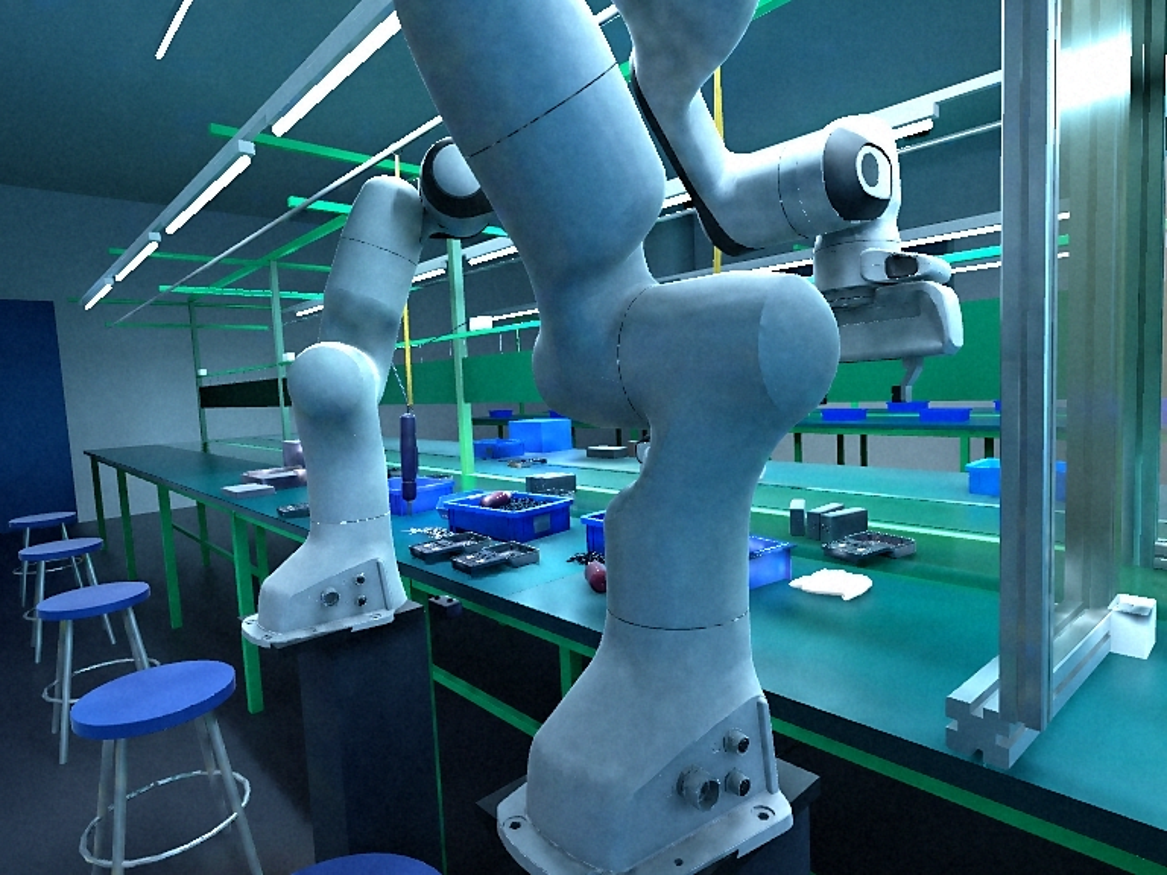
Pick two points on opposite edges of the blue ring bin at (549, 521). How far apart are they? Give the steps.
Physical size ≈ 27.5 cm
Edges: (448, 518), (569, 518)
Apparent size = 569 - 448 = 121 px
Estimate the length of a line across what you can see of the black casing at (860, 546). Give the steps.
Physical size ≈ 15.8 cm
Edges: (823, 551), (916, 541)
Apparent size = √((916 - 823)² + (551 - 541)²) = 94 px
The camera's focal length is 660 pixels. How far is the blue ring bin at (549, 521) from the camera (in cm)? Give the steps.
Distance = focal length × physical size / apparent size = 660 × 27.5 / 121 = 150.0 cm
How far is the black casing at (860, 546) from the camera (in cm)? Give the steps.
Distance = focal length × physical size / apparent size = 660 × 15.8 / 94 = 110.9 cm
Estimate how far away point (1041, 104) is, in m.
0.464
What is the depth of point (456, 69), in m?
0.357
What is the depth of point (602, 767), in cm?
42.8
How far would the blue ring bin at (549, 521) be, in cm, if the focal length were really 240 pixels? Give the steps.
Distance = focal length × physical size / apparent size = 240 × 27.5 / 121 = 54.5 cm
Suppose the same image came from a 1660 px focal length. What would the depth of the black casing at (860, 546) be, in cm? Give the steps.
Distance = focal length × physical size / apparent size = 1660 × 15.8 / 94 = 279.0 cm
